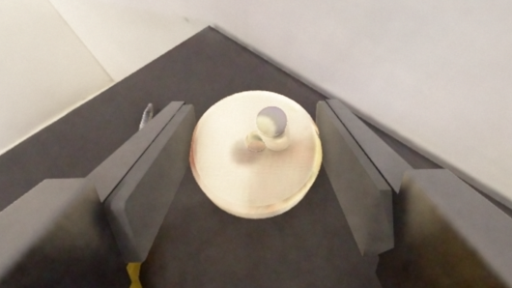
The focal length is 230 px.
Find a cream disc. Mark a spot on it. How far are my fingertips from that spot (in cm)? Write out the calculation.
Where the fingertips would meet: at (255, 123), depth ≈ 7.7 cm
Cream disc: at (270, 173), depth ≈ 6.5 cm
Forward = object depth - fingertip depth = 6.5 - 7.7 = -1.2 cm
Right of the fingertips ≈ 0.5 cm
Down from the fingertips ≈ 1.4 cm
Total distance = √(forward² + right² + down²) = √((-1.2)² + 0.5² + 1.4²) = 1.9 cm
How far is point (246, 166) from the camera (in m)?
0.066
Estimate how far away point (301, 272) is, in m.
0.091
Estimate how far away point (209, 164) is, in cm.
6.6
